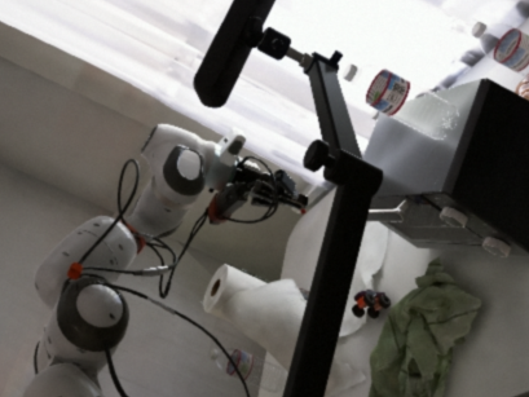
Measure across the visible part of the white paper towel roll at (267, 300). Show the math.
True size ≈ 15.3 cm
Edges: (243, 333), (283, 279)
Apparent size = sqrt((283 - 243)^2 + (333 - 279)^2) = 67 px
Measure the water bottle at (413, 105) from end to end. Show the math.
True size ≈ 18.1 cm
Edges: (355, 75), (454, 127)
Apparent size = sqrt((454 - 355)^2 + (127 - 75)^2) = 112 px
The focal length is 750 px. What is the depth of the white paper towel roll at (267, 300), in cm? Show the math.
Depth = focal length * true size / apparent size = 750 * 15.3 / 67 = 171.3 cm
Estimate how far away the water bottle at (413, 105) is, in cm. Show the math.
Depth = focal length * true size / apparent size = 750 * 18.1 / 112 = 121.2 cm
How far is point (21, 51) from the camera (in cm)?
203.0
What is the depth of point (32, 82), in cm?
217.0
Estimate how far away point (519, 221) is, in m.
1.166
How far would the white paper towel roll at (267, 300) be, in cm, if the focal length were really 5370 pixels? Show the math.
Depth = focal length * true size / apparent size = 5370 * 15.3 / 67 = 1226.3 cm
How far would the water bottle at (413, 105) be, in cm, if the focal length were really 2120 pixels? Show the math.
Depth = focal length * true size / apparent size = 2120 * 18.1 / 112 = 342.6 cm
